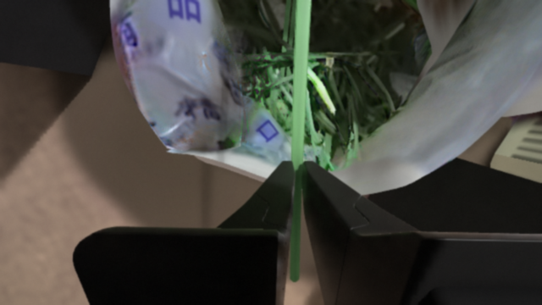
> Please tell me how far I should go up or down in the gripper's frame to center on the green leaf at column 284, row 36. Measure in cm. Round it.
Move the gripper 4cm up.
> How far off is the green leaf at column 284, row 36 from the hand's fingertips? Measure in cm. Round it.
Estimated at 28cm.
